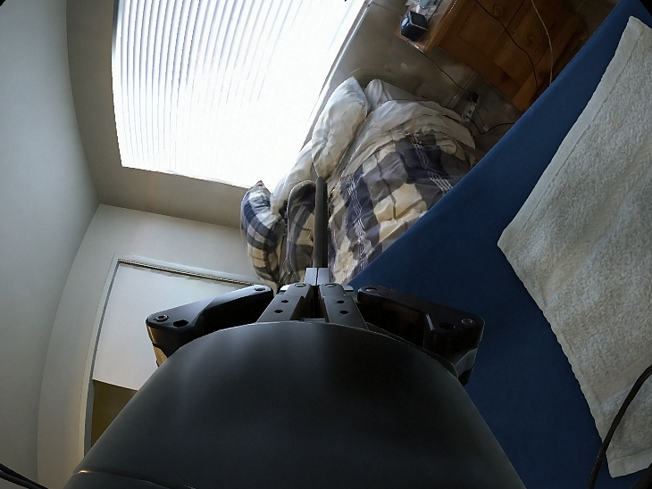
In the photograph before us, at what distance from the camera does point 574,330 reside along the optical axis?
0.427 ft

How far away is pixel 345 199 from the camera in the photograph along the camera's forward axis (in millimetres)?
1039

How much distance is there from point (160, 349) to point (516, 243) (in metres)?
0.244

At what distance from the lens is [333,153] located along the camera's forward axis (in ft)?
3.555

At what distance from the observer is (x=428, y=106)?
874 mm

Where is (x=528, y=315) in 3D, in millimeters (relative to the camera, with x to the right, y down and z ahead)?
(159, 55, 174)

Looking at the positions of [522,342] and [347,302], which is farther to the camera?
[522,342]

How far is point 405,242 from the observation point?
0.351m

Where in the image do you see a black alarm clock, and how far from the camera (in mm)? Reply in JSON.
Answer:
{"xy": [416, 31], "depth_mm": 751}

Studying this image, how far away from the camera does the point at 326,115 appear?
111.0 cm

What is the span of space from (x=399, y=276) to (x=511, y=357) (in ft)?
0.615

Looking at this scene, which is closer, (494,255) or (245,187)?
(494,255)

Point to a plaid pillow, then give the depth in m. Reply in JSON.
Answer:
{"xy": [264, 227], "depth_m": 1.627}

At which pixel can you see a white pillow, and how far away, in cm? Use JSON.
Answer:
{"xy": [326, 149], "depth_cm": 109.8}

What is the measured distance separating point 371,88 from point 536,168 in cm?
111.7

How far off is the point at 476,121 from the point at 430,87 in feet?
1.091

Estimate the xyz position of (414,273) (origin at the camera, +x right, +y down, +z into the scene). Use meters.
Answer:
(0.107, 0.035, 0.322)

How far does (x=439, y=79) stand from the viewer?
1307 mm

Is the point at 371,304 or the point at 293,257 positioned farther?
the point at 293,257

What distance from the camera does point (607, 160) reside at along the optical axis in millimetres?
113
